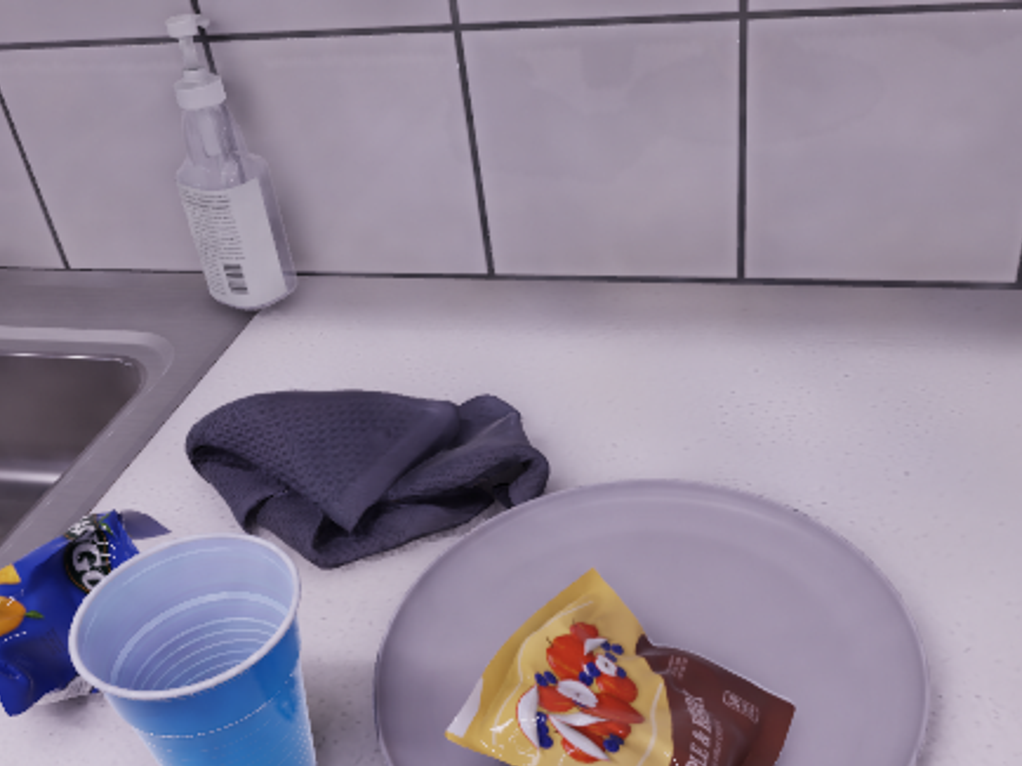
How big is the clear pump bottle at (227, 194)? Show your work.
True span: about 15.9 cm
Edges: (206, 108), (256, 308)
Apparent span = sqrt((256 - 206)^2 + (308 - 108)^2) = 206 px
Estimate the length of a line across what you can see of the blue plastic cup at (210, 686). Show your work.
True span: about 7.7 cm
Edges: (143, 740), (298, 617)
Apparent span = sqrt((298 - 143)^2 + (740 - 617)^2) = 198 px
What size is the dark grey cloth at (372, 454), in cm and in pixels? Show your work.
True span: about 19.3 cm
Edges: (226, 503), (514, 407)
Apparent span = sqrt((514 - 226)^2 + (503 - 407)^2) = 304 px
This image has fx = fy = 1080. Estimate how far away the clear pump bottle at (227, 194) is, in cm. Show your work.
Depth = focal length * true span / apparent span = 1080 * 15.9 / 206 = 83.4 cm
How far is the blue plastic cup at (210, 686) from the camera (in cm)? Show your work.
Depth = focal length * true span / apparent span = 1080 * 7.7 / 198 = 42.0 cm
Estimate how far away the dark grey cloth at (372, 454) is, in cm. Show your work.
Depth = focal length * true span / apparent span = 1080 * 19.3 / 304 = 68.6 cm
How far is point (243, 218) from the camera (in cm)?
83.4
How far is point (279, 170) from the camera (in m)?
0.875
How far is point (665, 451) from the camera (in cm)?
68.2
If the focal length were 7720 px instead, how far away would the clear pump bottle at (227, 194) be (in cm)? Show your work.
Depth = focal length * true span / apparent span = 7720 * 15.9 / 206 = 595.9 cm
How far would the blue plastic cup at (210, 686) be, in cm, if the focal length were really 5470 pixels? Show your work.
Depth = focal length * true span / apparent span = 5470 * 7.7 / 198 = 212.7 cm
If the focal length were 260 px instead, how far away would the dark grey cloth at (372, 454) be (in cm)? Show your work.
Depth = focal length * true span / apparent span = 260 * 19.3 / 304 = 16.5 cm
